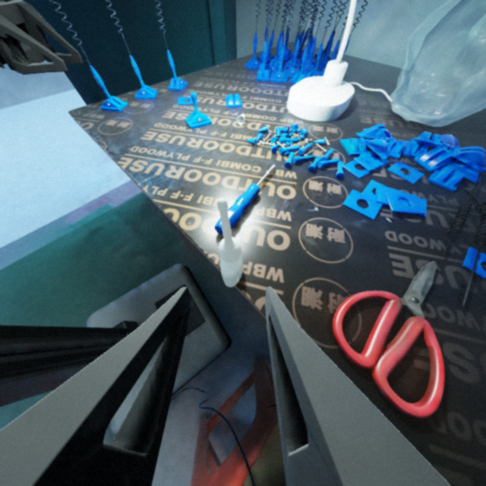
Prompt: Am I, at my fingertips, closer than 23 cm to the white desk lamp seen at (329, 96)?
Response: No.

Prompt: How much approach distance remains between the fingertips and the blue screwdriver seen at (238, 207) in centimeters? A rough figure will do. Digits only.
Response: 12

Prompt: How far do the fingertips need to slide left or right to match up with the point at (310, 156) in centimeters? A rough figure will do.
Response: right: 12

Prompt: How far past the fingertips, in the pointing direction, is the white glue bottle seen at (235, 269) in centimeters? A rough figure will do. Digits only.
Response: 3

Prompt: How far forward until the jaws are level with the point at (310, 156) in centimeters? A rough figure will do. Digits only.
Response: 23

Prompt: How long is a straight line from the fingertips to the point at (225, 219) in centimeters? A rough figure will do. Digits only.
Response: 5

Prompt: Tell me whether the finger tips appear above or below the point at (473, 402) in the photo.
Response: Above.

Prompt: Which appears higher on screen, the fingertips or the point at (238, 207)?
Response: The point at (238, 207).

